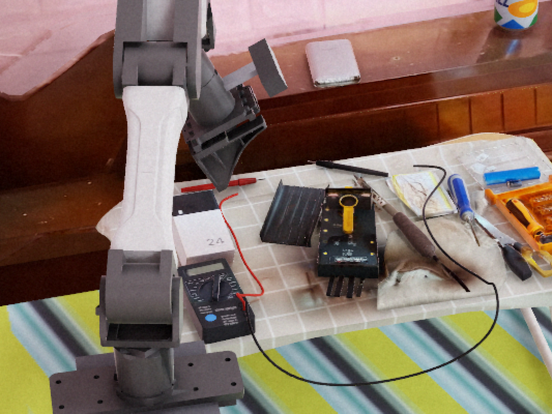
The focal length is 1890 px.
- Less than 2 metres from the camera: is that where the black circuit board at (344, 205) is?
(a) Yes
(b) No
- b
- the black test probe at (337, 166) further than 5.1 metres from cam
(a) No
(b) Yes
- a
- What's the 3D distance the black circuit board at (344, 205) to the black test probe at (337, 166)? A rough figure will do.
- 0.1 metres
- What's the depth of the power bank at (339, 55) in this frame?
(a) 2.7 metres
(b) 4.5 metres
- a
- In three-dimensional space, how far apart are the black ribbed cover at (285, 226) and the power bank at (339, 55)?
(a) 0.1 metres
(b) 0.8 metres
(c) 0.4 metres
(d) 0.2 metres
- c
